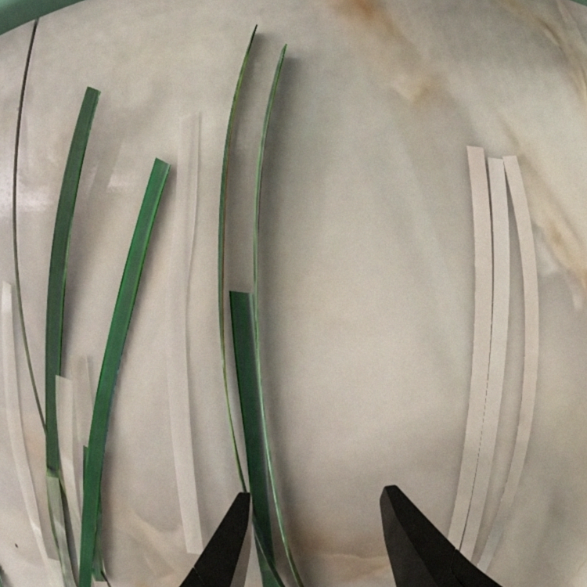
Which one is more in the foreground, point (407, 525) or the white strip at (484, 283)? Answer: point (407, 525)
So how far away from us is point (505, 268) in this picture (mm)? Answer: 149 millimetres
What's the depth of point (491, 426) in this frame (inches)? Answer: 6.1 inches
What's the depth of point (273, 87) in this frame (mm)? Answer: 133 millimetres
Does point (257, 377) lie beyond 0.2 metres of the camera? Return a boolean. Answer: false
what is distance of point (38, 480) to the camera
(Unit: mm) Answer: 149 millimetres
